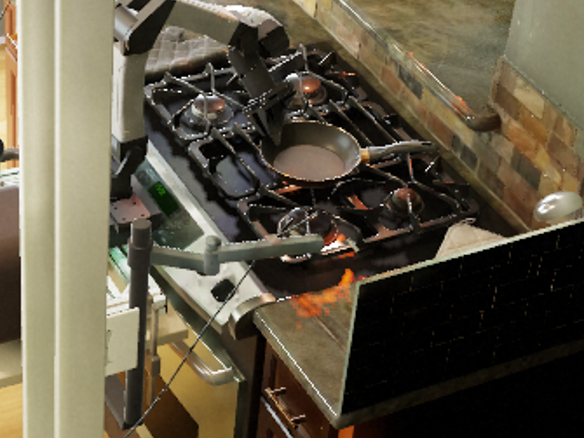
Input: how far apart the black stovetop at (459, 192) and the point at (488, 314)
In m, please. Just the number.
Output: 0.50
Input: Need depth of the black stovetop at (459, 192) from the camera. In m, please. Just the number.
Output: 3.28
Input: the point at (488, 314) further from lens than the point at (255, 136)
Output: no
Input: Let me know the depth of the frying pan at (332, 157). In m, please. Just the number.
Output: 3.21
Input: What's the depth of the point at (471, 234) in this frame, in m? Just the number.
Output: 3.20
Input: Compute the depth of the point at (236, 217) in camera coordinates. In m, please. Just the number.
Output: 3.21
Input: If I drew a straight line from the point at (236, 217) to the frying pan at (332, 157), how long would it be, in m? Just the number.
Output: 0.22
